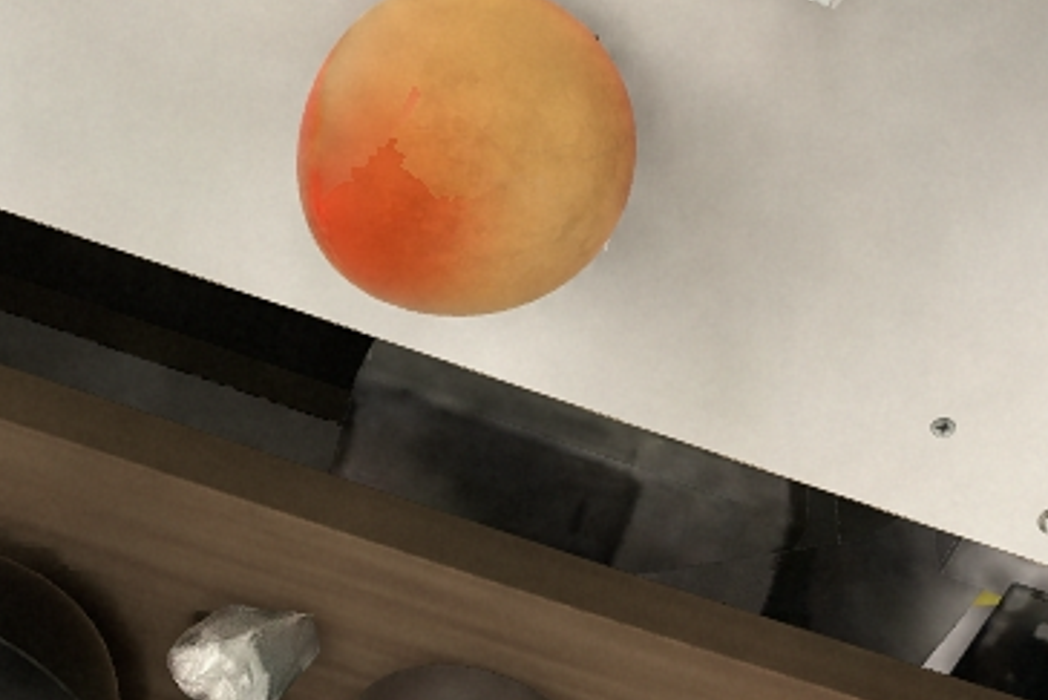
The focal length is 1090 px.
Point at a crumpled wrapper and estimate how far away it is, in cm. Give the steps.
Position in the image: (263, 646)
Edge pixels: (207, 619), (290, 688)
Apparent size = sqrt((290 - 207)**2 + (688 - 619)**2) = 108 px
Real size ~ 4.8 cm
Distance = focal length * real size / apparent size = 1090 * 4.8 / 108 = 48.4 cm
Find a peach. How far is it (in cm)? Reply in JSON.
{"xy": [410, 174], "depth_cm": 20.1}
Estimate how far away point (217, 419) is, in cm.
132.7
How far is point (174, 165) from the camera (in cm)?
29.3
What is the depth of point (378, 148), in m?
0.202
